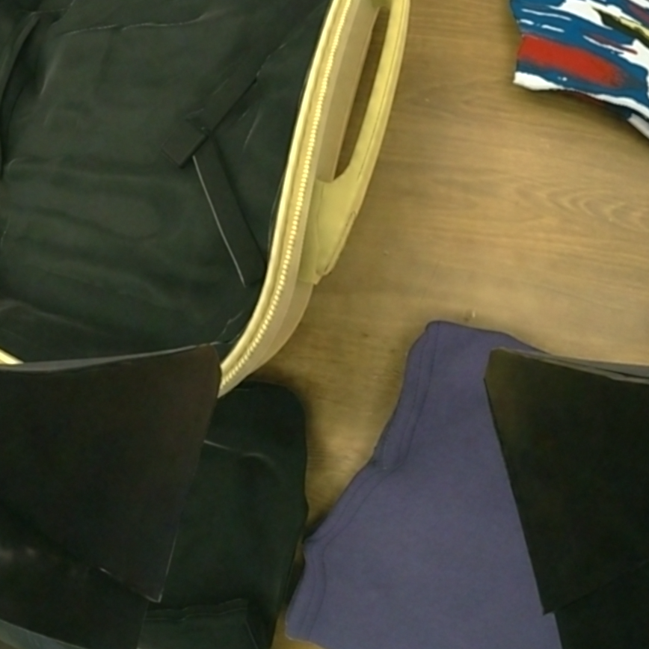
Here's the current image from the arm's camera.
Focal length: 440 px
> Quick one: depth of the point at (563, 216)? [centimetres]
about 25.4 centimetres
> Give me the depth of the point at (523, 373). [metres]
about 0.082 metres
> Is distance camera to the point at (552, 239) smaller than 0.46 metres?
yep
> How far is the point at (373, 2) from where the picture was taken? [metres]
about 0.211 metres
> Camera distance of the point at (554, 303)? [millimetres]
about 256 millimetres
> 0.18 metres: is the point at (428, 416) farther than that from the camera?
yep
